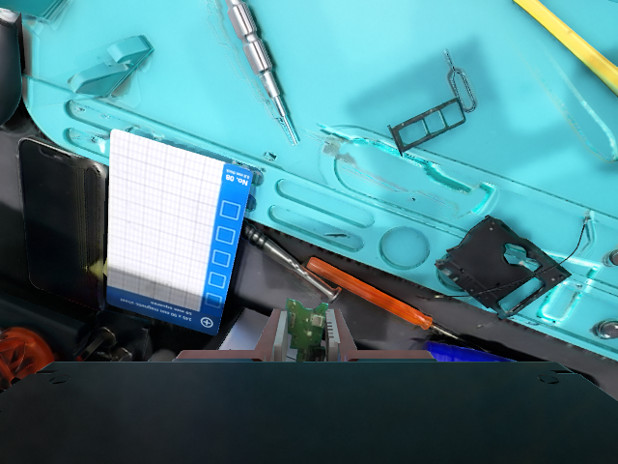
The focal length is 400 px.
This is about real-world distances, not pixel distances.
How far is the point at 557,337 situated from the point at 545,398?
0.216 meters

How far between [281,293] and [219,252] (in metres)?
0.060

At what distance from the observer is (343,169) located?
25.6cm

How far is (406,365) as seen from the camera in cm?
10.6

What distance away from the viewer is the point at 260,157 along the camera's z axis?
0.868 feet

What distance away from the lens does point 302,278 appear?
30.2cm

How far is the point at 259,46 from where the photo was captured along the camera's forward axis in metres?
0.226

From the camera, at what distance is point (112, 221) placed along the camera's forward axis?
287 mm

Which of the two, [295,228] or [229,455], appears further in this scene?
[295,228]

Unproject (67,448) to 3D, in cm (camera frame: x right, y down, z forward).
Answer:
(-4.4, 3.9, 7.3)

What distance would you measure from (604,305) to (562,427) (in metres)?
0.226

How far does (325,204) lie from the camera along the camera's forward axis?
0.882 feet

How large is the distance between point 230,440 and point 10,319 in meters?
0.394

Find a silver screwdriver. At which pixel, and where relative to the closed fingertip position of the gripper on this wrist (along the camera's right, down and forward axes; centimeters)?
(251,40), offset (-3.1, -15.4, 3.1)

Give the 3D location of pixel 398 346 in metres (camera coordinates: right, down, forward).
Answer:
(0.069, 0.088, 0.309)

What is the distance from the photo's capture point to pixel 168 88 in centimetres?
25.8

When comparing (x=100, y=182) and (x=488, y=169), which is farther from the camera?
(x=100, y=182)

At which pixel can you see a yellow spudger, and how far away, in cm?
(536,8), 19.6 cm

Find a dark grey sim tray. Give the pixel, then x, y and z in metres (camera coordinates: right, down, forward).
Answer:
(437, 109), at (0.073, -0.069, 0.227)

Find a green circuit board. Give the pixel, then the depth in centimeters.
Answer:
(303, 340), 19.2 centimeters

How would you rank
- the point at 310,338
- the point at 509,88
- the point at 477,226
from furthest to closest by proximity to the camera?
1. the point at 477,226
2. the point at 509,88
3. the point at 310,338
